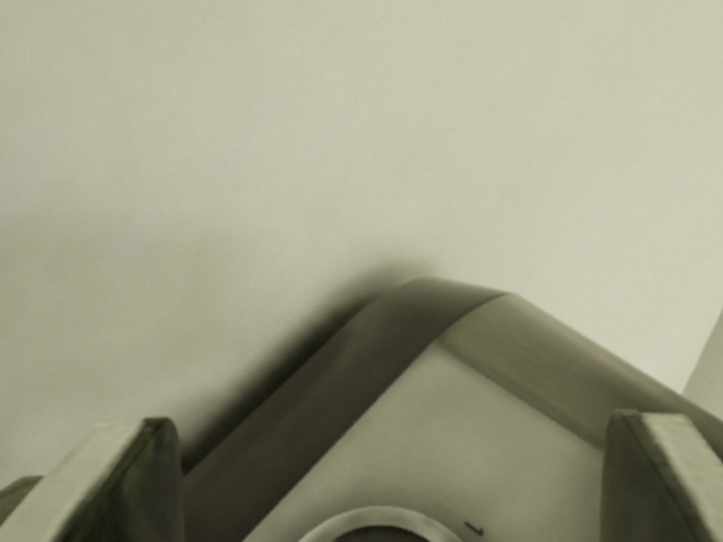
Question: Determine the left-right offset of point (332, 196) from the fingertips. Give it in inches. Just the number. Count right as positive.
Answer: -0.4

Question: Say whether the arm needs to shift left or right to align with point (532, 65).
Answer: right

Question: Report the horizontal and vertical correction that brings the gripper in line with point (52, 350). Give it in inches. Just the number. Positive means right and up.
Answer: (-1.7, +0.3)

